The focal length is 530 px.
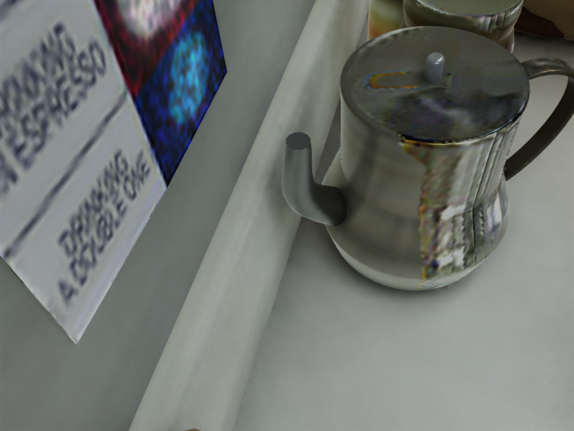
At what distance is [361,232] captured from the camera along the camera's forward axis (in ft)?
0.994

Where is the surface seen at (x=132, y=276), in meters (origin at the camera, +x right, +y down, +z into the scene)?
(-0.054, 0.021, 0.183)

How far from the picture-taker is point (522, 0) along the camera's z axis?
0.321 meters

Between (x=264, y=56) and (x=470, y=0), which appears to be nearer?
(x=264, y=56)

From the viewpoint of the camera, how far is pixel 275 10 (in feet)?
0.947

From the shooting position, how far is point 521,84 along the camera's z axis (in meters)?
0.256

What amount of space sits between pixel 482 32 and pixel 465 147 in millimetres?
119

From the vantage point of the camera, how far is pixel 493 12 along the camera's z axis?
1.027 ft

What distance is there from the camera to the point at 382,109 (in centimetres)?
25.4

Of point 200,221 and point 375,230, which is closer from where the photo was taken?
point 200,221

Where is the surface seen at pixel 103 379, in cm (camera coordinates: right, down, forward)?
(-6.1, 5.5, 17.6)

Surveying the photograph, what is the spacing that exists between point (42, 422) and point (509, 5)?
12.58 inches

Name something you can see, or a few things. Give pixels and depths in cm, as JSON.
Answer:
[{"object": "steel teapot", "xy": [411, 155], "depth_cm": 24.7}]

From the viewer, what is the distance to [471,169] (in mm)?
254

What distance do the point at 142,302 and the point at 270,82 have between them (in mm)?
159

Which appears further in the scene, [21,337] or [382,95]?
[382,95]

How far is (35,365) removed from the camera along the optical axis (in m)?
0.140

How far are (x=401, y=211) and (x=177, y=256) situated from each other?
125mm
